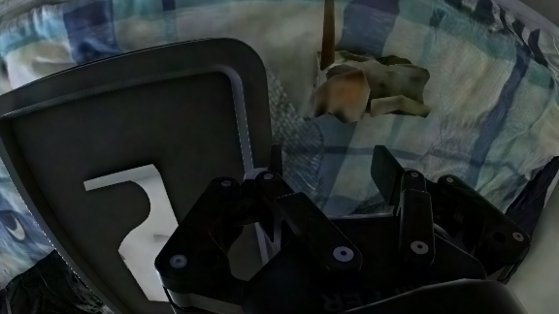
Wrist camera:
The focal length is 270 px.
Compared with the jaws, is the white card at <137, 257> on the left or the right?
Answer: left
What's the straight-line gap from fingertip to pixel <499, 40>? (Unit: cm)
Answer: 35.7
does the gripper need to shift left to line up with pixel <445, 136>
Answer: No.
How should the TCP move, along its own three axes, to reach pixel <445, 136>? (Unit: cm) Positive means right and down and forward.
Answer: (21.2, 5.6, 17.0)
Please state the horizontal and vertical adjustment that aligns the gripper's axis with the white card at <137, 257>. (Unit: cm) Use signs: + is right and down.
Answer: (-18.2, 12.8)
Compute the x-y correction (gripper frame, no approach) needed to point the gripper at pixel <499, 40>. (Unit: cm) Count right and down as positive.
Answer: (29.4, -9.7)
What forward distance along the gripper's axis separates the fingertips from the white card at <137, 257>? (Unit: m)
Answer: 0.022
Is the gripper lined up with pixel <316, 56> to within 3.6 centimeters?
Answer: No.
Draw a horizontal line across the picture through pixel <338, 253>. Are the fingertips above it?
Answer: Yes.
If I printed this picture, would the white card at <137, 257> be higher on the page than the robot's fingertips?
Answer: No.
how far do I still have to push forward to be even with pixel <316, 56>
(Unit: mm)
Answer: 137
